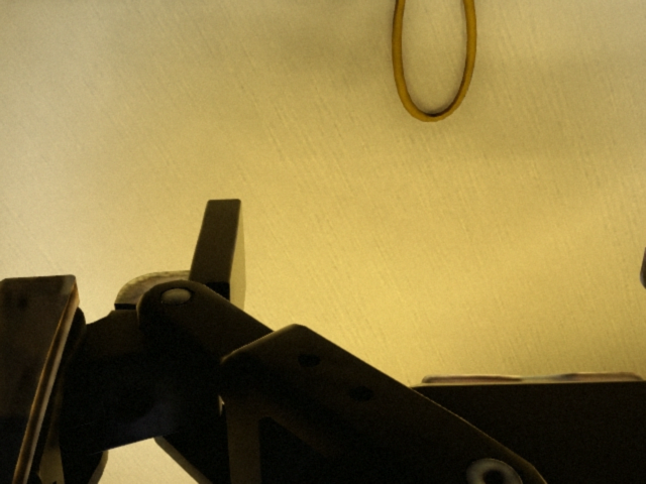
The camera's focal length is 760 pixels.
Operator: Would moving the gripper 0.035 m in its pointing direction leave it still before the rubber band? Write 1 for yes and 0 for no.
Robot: 1
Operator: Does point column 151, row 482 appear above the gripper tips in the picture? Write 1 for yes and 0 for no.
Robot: 0.
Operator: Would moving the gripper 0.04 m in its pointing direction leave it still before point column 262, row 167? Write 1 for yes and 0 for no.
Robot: 1
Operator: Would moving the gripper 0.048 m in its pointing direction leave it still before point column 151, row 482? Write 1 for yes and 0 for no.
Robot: 1
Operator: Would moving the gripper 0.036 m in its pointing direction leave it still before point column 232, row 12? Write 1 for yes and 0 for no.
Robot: 1
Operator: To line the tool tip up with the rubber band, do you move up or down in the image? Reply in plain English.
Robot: Up, toward the rubber band.
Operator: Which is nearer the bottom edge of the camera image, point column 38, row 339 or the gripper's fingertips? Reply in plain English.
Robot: Point column 38, row 339 is nearer the bottom of the camera image than the gripper's fingertips.
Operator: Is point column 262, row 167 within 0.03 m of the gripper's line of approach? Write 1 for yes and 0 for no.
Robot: 0
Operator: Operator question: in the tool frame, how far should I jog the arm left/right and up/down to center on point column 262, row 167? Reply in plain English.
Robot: Go 0.044 m left and 0.021 m down.
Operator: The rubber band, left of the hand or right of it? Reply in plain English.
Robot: right
